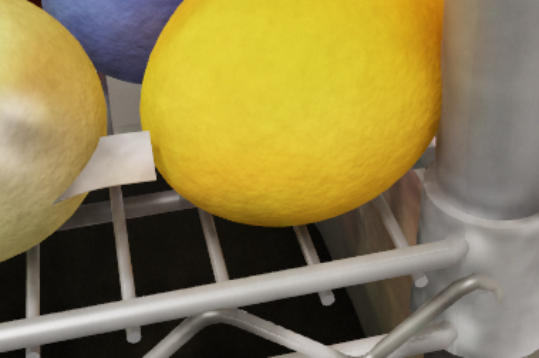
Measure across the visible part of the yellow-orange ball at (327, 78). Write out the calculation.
Physical span ≈ 6.2 cm
Edge pixels: (143, 75), (440, 80)
Span in pixels = √((440 - 143)² + (80 - 75)²) = 297 px
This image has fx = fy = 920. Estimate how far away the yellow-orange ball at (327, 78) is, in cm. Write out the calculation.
Depth = focal length × physical span / span in pixels = 920 × 6.2 / 297 = 19.2 cm
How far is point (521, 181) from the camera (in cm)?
18.6
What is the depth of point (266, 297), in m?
0.184
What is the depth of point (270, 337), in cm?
18.9
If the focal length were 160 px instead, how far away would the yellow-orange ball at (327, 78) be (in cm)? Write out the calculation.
Depth = focal length × physical span / span in pixels = 160 × 6.2 / 297 = 3.3 cm
